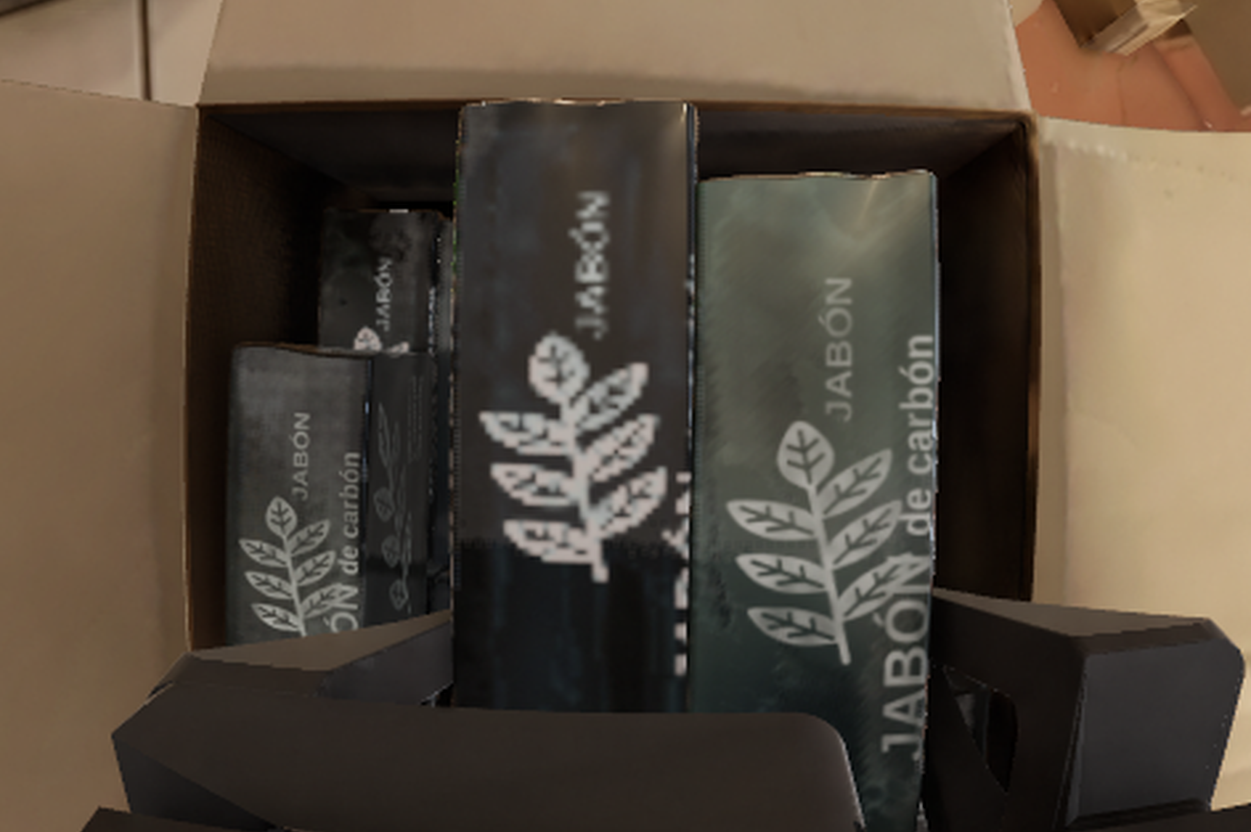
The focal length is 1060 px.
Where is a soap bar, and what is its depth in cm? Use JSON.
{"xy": [783, 390], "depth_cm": 14.5}
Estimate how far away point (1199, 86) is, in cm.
121.6
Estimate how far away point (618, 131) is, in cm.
15.0
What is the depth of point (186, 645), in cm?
21.1
